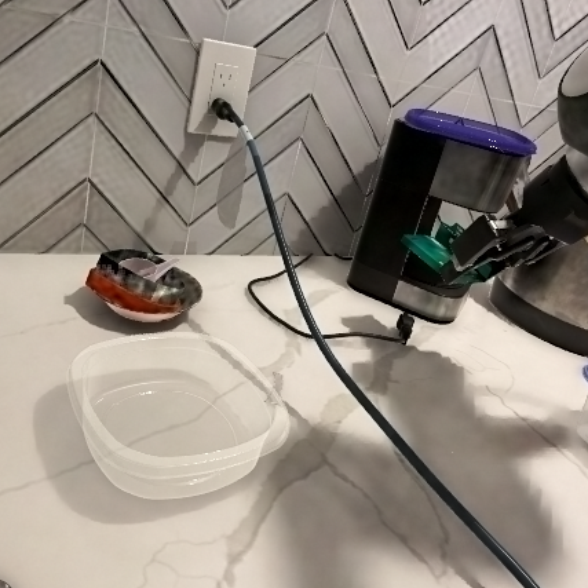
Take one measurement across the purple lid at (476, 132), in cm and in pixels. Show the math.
Physical size ~ 17.0 cm
Edge pixels: (404, 114), (536, 147)
Size in the image = sqrt((536 - 404)**2 + (147 - 114)**2) = 136 px
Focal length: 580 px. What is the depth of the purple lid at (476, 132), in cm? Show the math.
Distance from the camera = focal length * physical size / size in the image = 580 * 17.0 / 136 = 72.5 cm
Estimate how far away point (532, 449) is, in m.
0.587
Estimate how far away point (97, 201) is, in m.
0.763
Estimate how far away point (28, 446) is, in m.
0.454
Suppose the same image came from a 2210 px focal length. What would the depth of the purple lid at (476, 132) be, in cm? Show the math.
Distance from the camera = focal length * physical size / size in the image = 2210 * 17.0 / 136 = 276.2 cm
